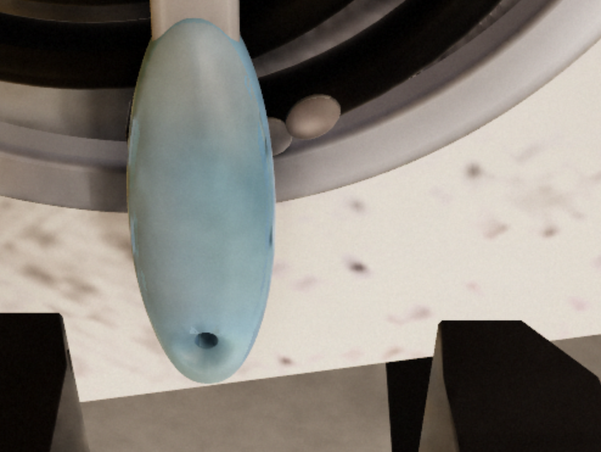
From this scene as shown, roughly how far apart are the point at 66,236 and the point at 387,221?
0.154ft

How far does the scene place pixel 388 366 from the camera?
2.598ft

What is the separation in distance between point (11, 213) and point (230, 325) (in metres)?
0.04

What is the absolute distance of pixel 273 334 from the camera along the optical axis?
194 millimetres

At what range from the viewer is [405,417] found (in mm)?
758

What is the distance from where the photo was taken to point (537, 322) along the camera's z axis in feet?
0.63

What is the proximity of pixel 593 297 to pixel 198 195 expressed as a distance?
0.08 metres

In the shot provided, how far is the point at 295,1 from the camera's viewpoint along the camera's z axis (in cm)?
13.2

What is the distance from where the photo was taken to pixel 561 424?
0.10 meters

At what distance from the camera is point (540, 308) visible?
19.0cm

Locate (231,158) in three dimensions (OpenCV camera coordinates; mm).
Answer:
(-8, -7, 136)

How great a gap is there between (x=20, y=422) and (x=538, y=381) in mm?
44

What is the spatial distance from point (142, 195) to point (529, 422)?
5.7 centimetres

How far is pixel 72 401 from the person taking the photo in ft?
0.34

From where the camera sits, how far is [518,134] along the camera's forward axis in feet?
0.55

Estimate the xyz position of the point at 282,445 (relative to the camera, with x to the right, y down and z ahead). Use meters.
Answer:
(-0.017, 0.212, 1.179)

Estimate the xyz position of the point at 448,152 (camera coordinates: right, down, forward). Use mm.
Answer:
(20, -10, 170)
